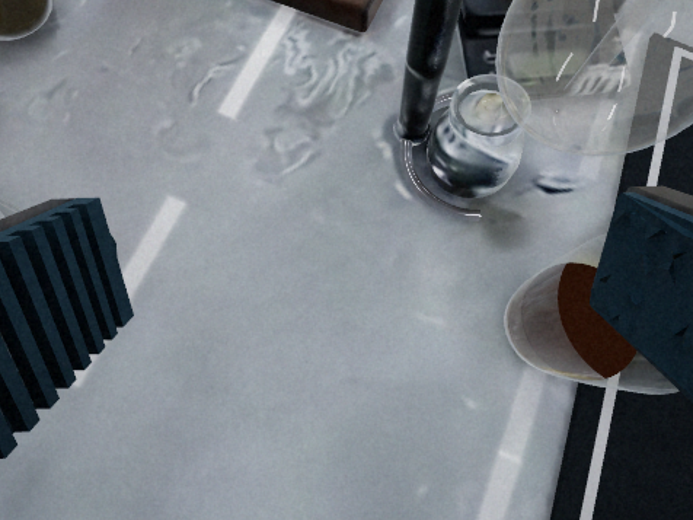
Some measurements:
Which object lies further away from the lens, the surface at (303, 2) or the surface at (446, 28)? Tell me briefly. Answer: It would be the surface at (303, 2).
I'd like to know which is nearer the camera: the surface at (645, 442) or the surface at (367, 13). Tell me briefly. Answer: Looks like the surface at (645, 442).
Let me know the depth of the surface at (664, 153). Tell me briefly. Answer: 294 millimeters or so.
